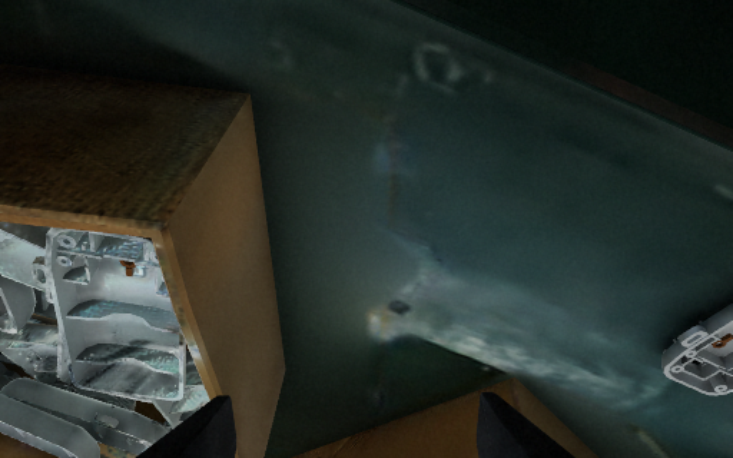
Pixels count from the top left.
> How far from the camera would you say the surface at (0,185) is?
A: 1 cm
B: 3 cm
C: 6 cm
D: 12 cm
D
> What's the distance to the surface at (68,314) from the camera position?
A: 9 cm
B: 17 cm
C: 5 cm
B
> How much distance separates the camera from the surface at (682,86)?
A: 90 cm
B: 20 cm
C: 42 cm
A
